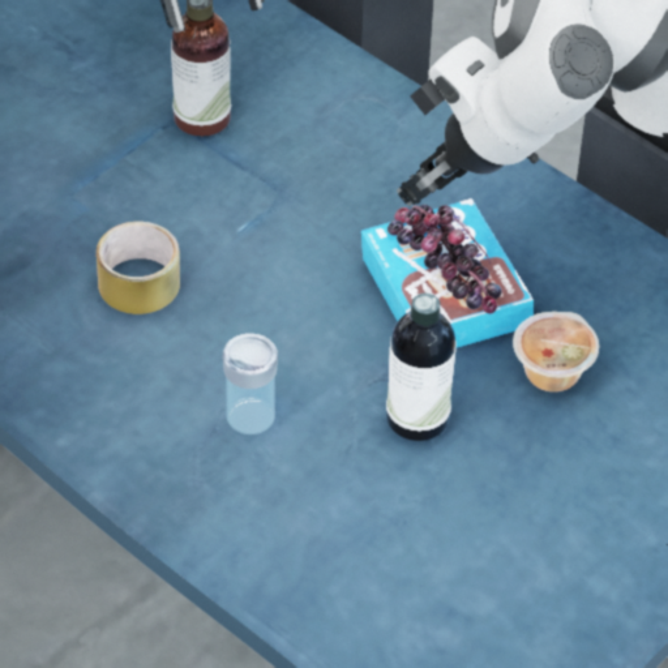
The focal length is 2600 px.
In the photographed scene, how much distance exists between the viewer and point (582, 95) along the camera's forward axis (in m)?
2.465

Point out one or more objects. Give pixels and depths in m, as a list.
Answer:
- clear blue container (247, 419): 2.728 m
- brown container (212, 116): 3.020 m
- dark red grapes (418, 218): 2.857 m
- orange jelly cup (549, 335): 2.778 m
- yellow tape roll (158, 238): 2.880 m
- dark bottle (418, 345): 2.642 m

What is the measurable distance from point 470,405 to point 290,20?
640 mm

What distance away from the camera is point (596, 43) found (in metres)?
2.469

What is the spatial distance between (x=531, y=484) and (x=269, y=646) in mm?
337

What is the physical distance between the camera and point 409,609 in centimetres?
260.7

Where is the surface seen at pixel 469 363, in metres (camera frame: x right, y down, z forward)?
(0.147, 0.032, 2.824)

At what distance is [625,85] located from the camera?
2.575m

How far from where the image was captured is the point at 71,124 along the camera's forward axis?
120.22 inches

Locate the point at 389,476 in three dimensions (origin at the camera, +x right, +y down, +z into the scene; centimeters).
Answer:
(5.8, 14.9, 271.8)

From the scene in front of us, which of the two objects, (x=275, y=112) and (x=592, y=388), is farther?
(x=275, y=112)

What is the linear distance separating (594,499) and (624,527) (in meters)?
0.047

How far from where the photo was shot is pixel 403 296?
281.8 cm

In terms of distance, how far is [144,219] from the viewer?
2.954 m

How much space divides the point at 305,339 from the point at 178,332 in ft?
0.460

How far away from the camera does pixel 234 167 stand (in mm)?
3013

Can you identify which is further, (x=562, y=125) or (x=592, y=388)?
(x=592, y=388)

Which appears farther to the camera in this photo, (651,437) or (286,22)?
(286,22)
